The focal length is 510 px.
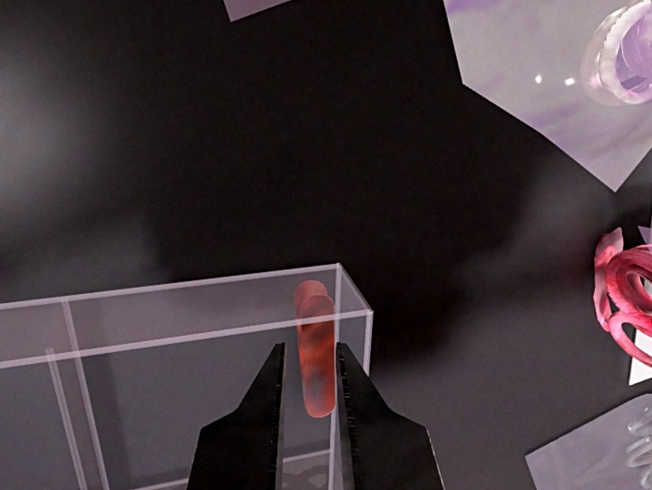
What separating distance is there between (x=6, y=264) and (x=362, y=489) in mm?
91

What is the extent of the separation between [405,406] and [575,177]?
8.7 centimetres

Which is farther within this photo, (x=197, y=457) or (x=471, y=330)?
(x=471, y=330)

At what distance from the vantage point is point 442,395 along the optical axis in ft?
0.564

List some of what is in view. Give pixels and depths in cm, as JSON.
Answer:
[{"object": "hair clip", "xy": [323, 334], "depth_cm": 13.3}]

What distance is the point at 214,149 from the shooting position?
4.53 inches

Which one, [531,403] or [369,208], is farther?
[531,403]

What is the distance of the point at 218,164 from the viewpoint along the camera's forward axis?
11.7 cm

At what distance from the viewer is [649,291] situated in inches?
6.90

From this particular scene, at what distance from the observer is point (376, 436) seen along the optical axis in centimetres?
8.5

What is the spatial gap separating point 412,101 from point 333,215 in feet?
0.111

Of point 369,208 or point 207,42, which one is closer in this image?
point 207,42

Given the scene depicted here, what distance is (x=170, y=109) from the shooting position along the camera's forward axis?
109 millimetres

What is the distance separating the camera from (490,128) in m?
0.134

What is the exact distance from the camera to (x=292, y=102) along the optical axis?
0.116m

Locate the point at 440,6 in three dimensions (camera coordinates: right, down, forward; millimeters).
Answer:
(26, -54, 116)

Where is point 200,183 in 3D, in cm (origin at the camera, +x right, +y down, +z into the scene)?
(-2.9, -1.4, 11.8)

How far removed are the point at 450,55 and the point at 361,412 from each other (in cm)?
8.4
